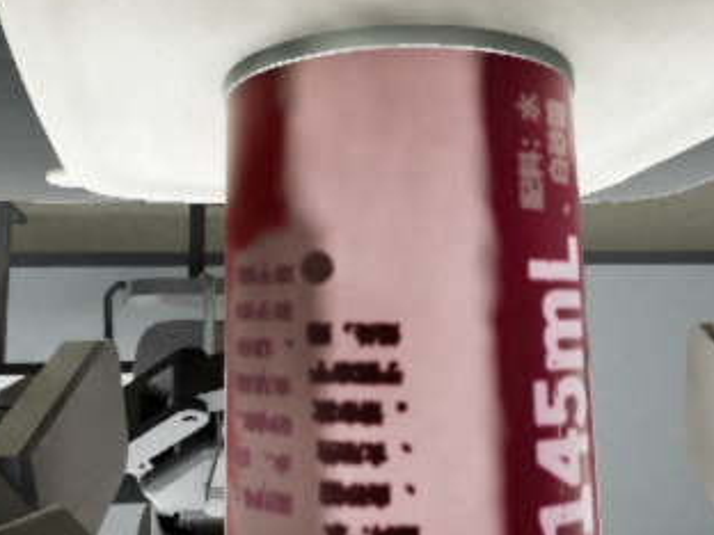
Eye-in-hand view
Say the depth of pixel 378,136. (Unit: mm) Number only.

127

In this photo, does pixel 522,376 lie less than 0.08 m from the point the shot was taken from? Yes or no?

No

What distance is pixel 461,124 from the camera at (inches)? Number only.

5.0

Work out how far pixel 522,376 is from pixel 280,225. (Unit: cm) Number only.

3.6

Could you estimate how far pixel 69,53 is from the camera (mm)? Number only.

140

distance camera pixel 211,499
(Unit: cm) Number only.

35.7

